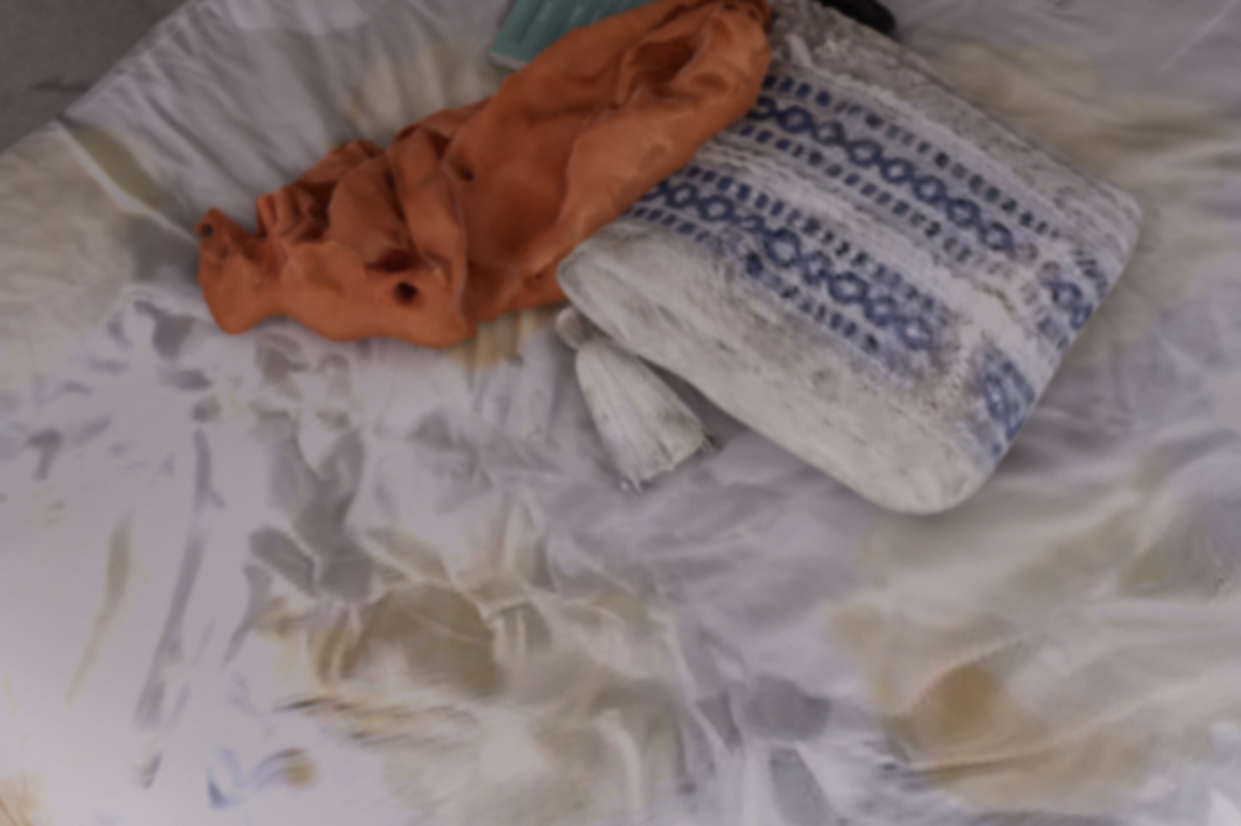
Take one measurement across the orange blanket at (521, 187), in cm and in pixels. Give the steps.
Physical size: about 64.0 cm
Edge pixels: (227, 333), (767, 66)
Apparent size = sqrt((767 - 227)^2 + (333 - 66)^2) = 602 px
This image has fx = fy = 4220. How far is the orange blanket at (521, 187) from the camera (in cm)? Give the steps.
Depth = focal length * physical size / apparent size = 4220 * 64.0 / 602 = 448.6 cm
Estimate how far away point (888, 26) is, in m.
4.680
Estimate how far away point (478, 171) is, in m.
4.542
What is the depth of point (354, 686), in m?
4.222
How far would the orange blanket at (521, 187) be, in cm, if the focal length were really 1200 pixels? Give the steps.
Depth = focal length * physical size / apparent size = 1200 * 64.0 / 602 = 127.6 cm
